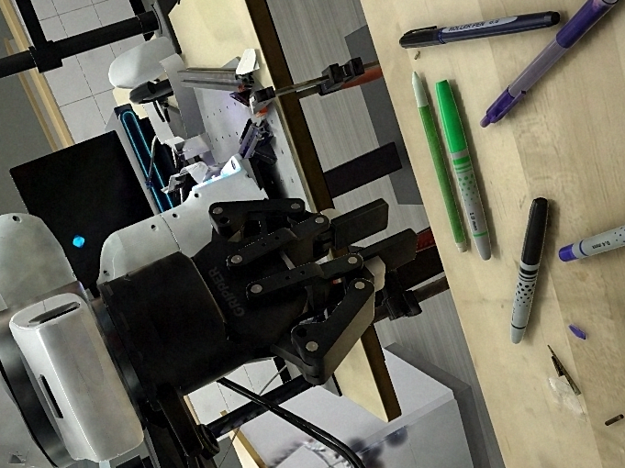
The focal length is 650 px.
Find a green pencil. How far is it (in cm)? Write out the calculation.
Pixel: (452, 208)
Opposite edges: (414, 71), (463, 252)
Span in pixels = √((463 − 414)² + (252 − 71)²) = 188 px
Real span ≈ 14.4 cm
Distance = focal length × real span ÷ span in pixels = 650 × 14.4 ÷ 188 = 49.8 cm
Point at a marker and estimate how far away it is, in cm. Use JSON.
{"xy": [523, 278], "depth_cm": 45.4}
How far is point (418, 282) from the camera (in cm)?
99.0
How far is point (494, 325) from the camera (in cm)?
53.9
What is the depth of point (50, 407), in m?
0.299
